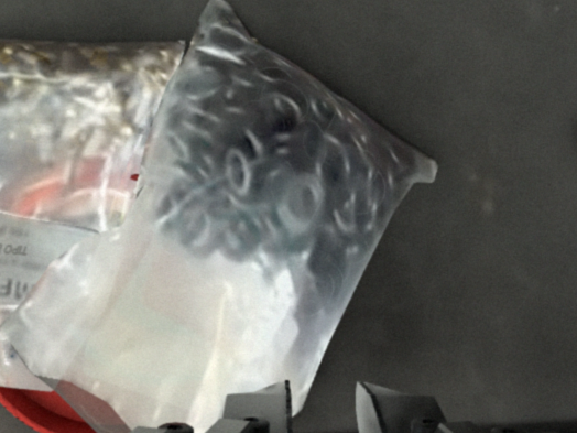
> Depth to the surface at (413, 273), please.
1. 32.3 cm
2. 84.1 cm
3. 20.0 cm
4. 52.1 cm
1. 32.3 cm
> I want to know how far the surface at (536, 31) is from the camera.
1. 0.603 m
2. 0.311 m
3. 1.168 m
2. 0.311 m
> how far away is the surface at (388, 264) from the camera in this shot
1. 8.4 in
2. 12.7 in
2. 12.7 in
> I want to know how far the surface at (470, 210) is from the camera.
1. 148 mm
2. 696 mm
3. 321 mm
3. 321 mm
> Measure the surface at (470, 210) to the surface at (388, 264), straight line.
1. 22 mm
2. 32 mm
2. 32 mm
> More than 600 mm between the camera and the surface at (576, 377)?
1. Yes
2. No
2. No
